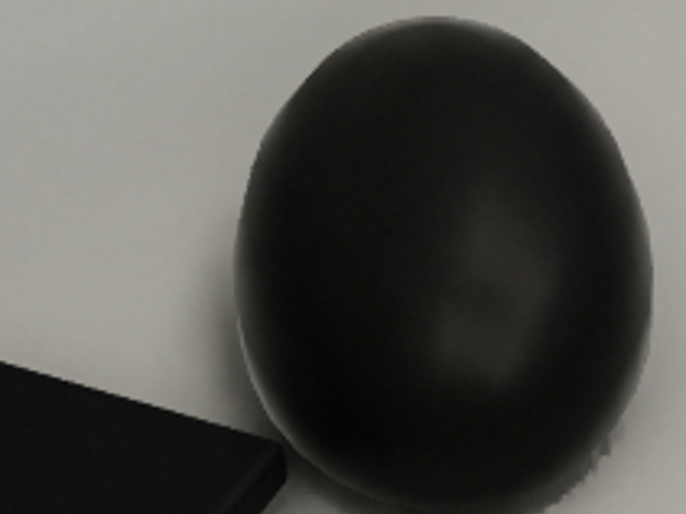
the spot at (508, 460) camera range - 31.6 centimetres
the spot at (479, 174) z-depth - 33.6 centimetres
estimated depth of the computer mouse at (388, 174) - 33.8 centimetres
